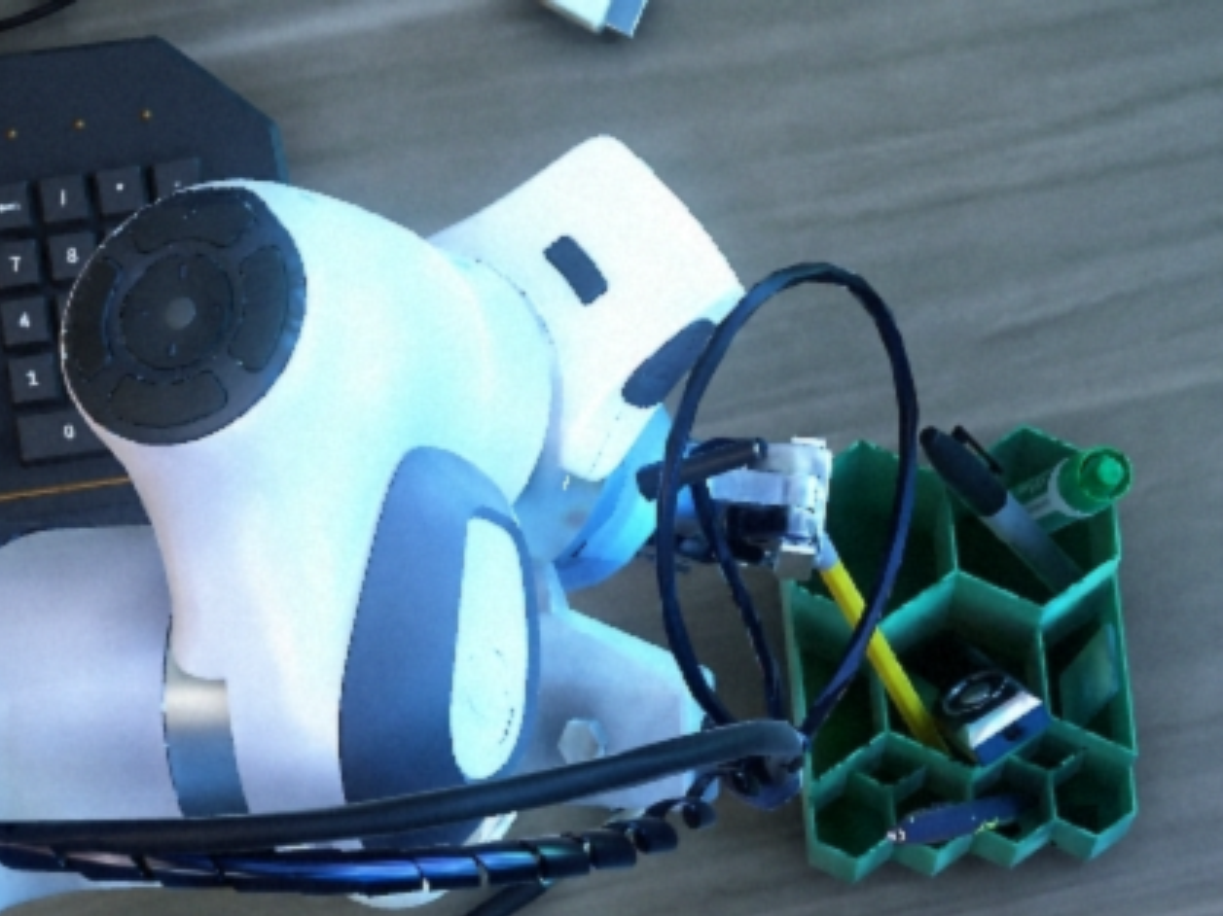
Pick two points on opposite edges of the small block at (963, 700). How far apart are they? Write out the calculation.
Actual span ~ 2.8 cm
Edge pixels: (937, 727), (998, 666)
Span in the image = sqrt((998 - 937)**2 + (727 - 666)**2) = 86 px
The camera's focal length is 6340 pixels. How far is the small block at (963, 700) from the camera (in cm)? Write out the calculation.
Distance = focal length * actual span / span in the image = 6340 * 2.8 / 86 = 206.4 cm
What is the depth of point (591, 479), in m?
1.71
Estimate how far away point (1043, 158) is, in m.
2.09
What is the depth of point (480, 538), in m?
1.62
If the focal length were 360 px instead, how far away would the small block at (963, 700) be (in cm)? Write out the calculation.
Distance = focal length * actual span / span in the image = 360 * 2.8 / 86 = 11.7 cm
